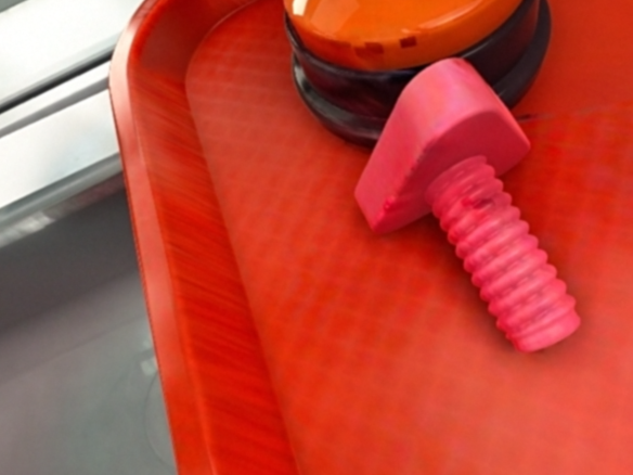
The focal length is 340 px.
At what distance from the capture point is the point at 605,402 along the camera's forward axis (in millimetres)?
60

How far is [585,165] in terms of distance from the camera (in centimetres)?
8.3

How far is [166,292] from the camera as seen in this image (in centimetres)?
10.2

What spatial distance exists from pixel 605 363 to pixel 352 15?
0.103 m

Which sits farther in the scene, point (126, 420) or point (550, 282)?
point (126, 420)

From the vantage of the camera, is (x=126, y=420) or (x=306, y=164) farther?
(x=126, y=420)

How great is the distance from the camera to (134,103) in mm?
143

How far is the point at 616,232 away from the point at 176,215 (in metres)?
0.125

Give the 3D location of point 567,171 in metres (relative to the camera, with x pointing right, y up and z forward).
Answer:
(0.073, 0.019, 0.084)

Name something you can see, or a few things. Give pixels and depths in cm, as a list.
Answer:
- pink toy screw (451, 120): 5.6 cm

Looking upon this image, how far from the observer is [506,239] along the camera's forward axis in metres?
0.064

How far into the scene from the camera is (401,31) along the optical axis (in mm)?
81

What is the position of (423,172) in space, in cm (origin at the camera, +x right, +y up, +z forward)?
(2.3, 1.3, 6.9)

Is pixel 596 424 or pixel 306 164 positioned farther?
pixel 306 164

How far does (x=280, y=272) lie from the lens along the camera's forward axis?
0.358 feet

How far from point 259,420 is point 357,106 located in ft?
0.289

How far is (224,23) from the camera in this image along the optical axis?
0.173m

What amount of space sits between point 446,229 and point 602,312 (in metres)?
0.044
